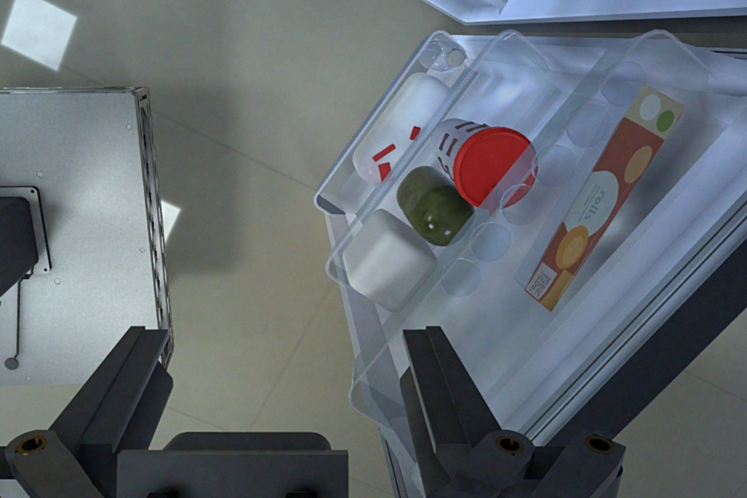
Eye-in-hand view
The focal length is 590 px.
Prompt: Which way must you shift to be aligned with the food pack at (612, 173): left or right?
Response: right

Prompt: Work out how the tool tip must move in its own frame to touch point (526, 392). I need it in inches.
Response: 7.6 to the right, 7.8 down, 10.3 forward

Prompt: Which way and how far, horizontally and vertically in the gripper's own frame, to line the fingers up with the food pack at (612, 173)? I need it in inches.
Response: 10.7 to the right, 0.7 down

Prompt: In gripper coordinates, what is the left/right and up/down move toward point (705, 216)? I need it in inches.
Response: 12.3 to the right, 1.4 down

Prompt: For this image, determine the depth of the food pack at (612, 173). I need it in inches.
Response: 20.5

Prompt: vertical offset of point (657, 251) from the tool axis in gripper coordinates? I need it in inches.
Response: 2.7 down

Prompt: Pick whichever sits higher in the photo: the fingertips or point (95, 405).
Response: the fingertips

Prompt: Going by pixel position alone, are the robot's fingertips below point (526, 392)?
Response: no

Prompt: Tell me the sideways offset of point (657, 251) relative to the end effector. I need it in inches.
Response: 11.2 to the right

